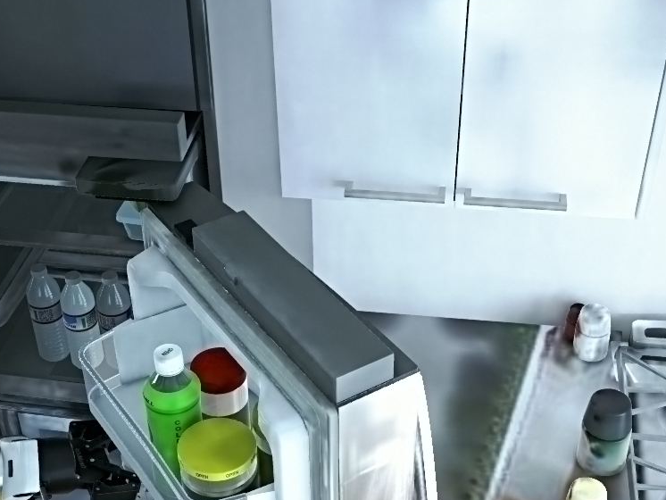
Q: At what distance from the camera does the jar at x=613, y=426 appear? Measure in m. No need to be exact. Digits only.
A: 2.1
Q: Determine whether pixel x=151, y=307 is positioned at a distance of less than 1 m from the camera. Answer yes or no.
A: No
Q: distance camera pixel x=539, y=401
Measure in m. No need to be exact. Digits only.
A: 2.3
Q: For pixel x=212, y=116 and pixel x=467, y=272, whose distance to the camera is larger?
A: pixel x=467, y=272
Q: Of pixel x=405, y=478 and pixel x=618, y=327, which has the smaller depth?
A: pixel x=405, y=478
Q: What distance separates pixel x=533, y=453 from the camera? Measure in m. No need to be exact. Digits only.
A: 2.2
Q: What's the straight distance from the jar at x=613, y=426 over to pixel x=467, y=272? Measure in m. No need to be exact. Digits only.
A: 0.5
